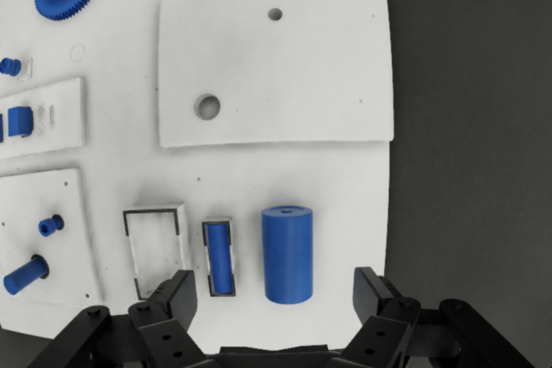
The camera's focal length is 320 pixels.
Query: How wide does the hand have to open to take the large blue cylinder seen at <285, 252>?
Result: 32 mm
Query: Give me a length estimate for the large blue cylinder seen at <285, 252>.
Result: 63 mm
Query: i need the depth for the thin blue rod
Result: 207 mm
